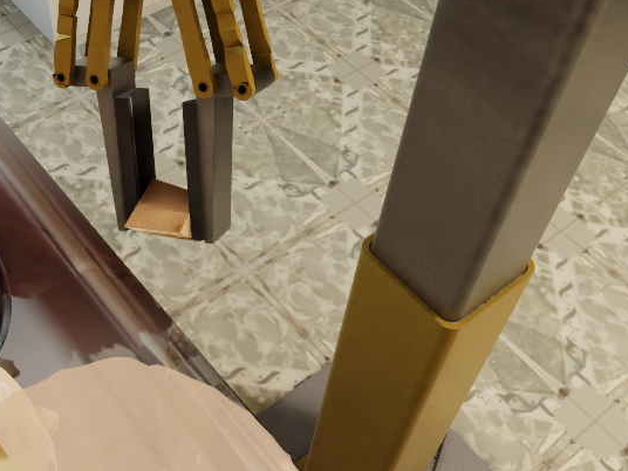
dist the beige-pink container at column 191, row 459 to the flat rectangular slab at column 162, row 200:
0.22 metres
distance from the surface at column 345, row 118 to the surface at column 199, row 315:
0.74 metres
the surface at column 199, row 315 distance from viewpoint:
1.83 metres
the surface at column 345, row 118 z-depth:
2.27 metres
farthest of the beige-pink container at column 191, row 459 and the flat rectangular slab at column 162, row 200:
the beige-pink container
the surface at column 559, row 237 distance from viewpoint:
2.09 metres
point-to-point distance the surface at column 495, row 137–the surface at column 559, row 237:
1.37 metres
